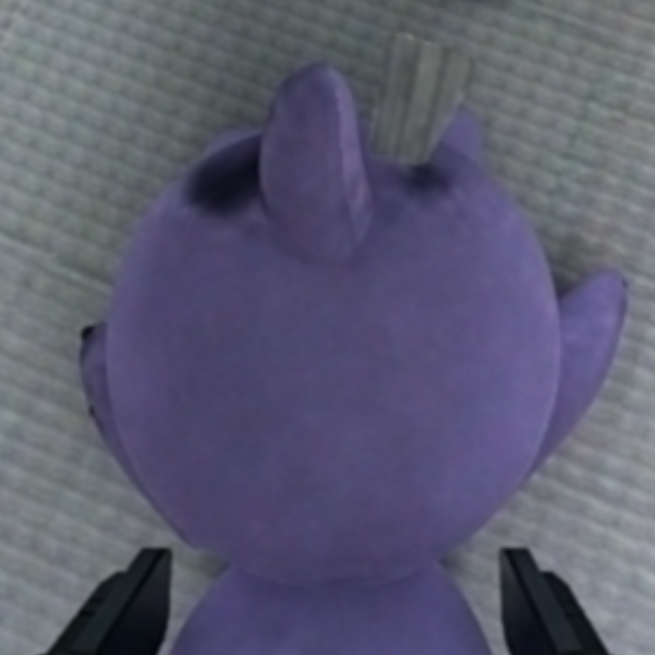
[INFO] camera depth of the point at (134, 208): 20.0 cm
[INFO] camera range to the purple plush toy at (402, 322): 11.2 cm
[INFO] the point at (94, 45) range from camera: 19.1 cm
